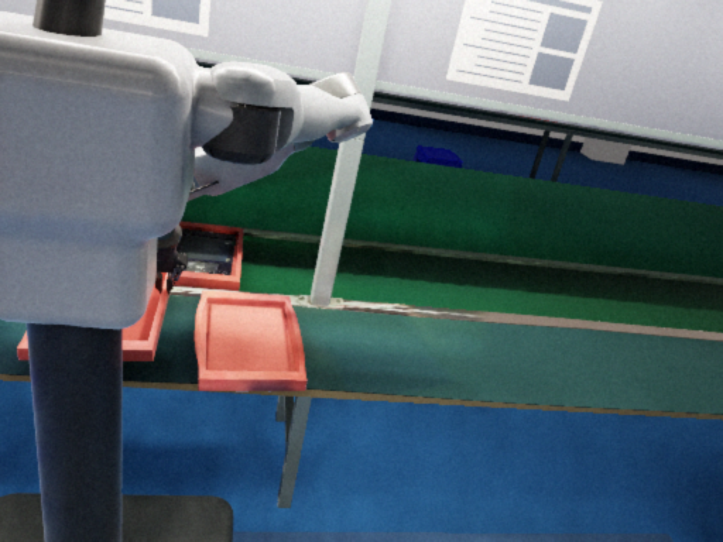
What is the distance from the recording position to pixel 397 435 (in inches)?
87.81

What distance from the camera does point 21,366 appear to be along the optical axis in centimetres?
111.7

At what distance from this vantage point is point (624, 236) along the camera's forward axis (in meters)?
2.463

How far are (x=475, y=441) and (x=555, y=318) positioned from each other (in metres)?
0.797

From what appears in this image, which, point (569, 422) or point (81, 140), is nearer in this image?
point (81, 140)

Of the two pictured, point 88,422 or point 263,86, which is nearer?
point 263,86

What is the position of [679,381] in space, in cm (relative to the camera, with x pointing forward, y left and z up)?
(152.1, -81.6, -28.4)

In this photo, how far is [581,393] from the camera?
4.563 feet

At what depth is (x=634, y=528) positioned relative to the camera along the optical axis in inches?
80.49

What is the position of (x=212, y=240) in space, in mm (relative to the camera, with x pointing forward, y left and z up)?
(1692, 425, 87)

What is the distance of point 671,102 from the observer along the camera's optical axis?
4.556 feet

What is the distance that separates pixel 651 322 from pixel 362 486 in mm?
1060

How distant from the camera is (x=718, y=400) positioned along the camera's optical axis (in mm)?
1478

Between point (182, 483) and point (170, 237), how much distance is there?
1.043 meters

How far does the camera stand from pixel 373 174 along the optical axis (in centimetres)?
255.8

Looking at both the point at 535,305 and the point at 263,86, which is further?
the point at 535,305

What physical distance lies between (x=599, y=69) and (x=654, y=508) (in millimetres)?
1634
